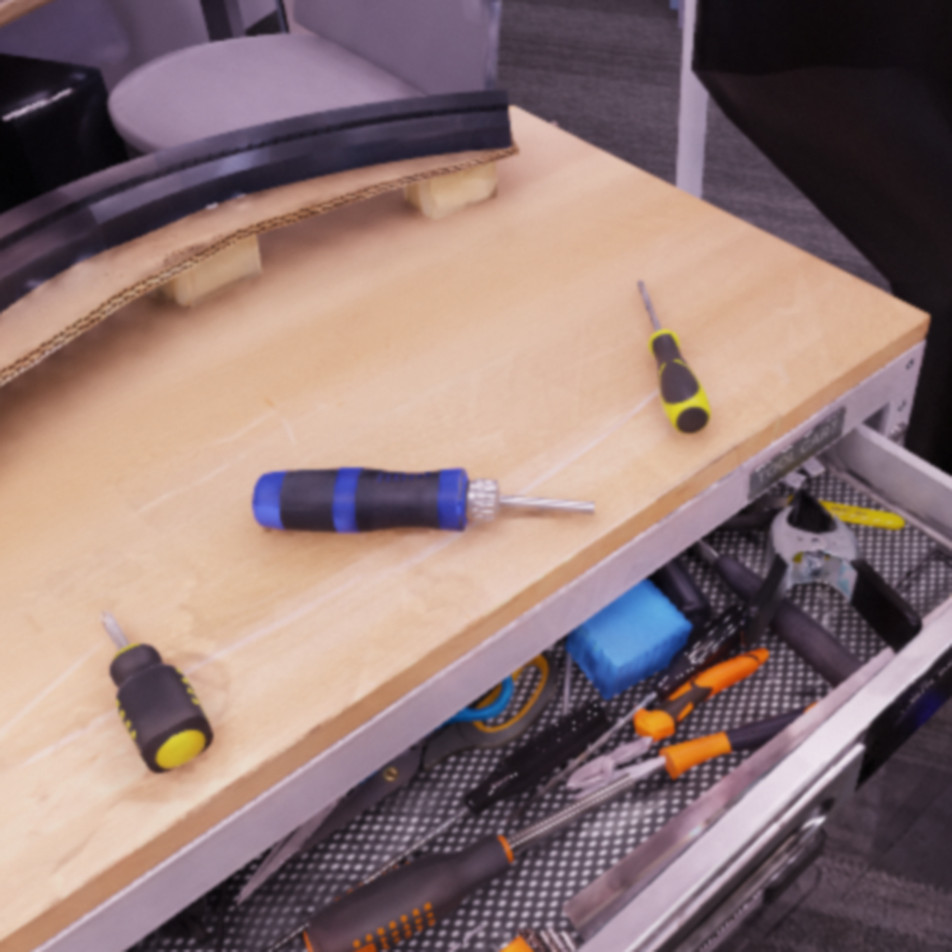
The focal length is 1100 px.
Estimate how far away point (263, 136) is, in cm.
80.6
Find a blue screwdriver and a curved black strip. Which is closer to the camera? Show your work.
Blue screwdriver: at (296, 494), depth ~ 57.9 cm
Curved black strip: at (141, 240), depth ~ 73.3 cm
Depths: 57.9 < 73.3
Answer: blue screwdriver
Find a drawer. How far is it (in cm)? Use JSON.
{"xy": [899, 481], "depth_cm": 76.2}
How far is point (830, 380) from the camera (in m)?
0.697
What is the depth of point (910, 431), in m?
1.188
